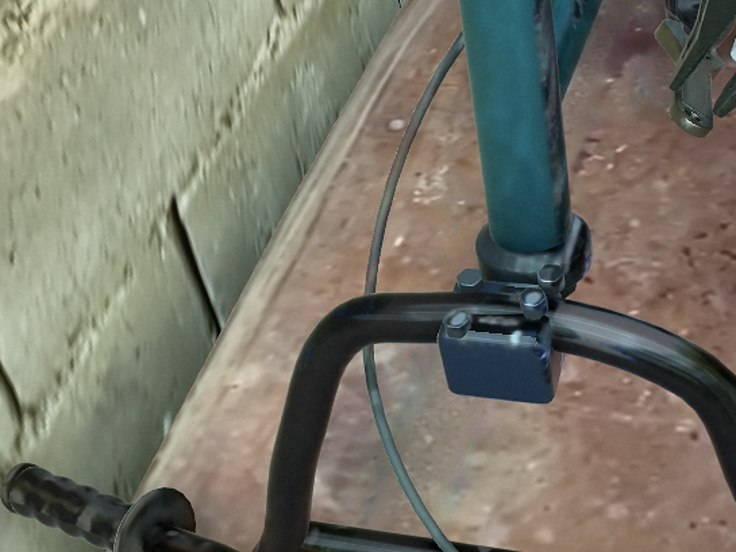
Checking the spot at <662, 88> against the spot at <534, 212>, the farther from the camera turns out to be the spot at <662, 88>.
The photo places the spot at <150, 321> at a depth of 1050 mm.
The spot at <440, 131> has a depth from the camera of 1067 mm.
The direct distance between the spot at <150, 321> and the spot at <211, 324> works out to 96 mm.
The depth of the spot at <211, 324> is 1140 mm.
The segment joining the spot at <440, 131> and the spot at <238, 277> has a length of 209 mm.
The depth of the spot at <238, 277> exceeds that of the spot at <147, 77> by 162 mm.
